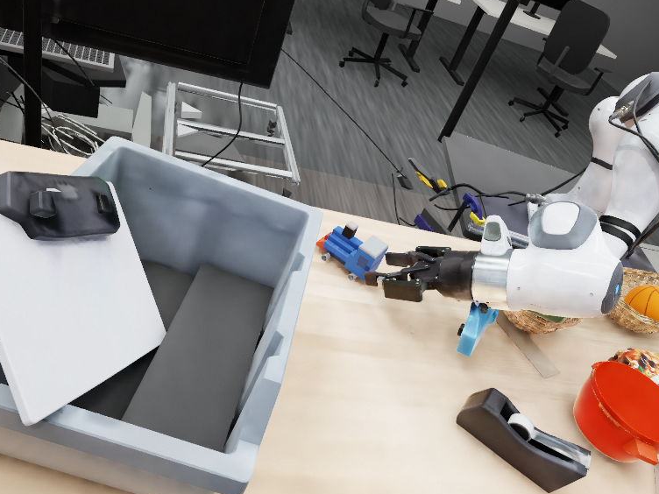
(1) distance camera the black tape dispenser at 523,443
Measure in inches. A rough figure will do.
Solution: 27 inches
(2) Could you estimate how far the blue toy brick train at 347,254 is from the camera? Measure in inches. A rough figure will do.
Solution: 34 inches
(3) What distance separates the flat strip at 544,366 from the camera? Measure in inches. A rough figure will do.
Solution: 34 inches
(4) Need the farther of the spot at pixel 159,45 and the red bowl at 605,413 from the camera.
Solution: The spot at pixel 159,45
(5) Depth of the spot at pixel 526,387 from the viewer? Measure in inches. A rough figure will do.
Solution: 32 inches
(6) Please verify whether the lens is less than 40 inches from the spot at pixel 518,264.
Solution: Yes
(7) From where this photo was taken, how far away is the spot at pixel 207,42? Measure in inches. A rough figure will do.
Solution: 63 inches
